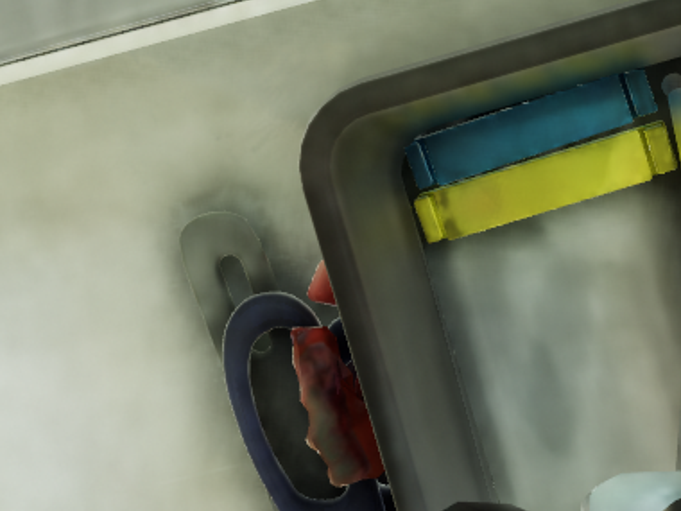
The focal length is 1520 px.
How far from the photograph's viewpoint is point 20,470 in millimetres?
429

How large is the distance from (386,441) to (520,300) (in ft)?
0.20

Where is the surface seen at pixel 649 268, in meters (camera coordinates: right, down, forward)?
(0.078, 0.003, 0.381)

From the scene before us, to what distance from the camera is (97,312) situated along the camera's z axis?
0.42 metres

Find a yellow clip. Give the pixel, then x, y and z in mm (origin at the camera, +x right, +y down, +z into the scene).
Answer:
[603, 165], at (64, -22, 369)

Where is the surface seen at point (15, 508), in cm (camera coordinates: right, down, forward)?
(-9.0, 7.0, 43.1)

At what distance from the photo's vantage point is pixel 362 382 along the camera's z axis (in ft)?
1.15

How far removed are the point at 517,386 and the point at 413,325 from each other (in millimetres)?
40

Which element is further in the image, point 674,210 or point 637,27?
point 674,210

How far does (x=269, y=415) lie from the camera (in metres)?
0.41

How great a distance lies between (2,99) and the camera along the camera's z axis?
409 millimetres

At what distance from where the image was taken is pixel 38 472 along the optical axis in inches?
16.86

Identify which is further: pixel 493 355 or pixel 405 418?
pixel 493 355

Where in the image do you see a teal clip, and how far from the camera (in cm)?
(438, 153), 37.5 cm

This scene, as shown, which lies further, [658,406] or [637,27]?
[658,406]

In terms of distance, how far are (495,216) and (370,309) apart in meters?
0.05

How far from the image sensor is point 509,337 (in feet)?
1.28

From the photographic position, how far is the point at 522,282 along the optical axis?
1.270ft

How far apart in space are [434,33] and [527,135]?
0.130 feet
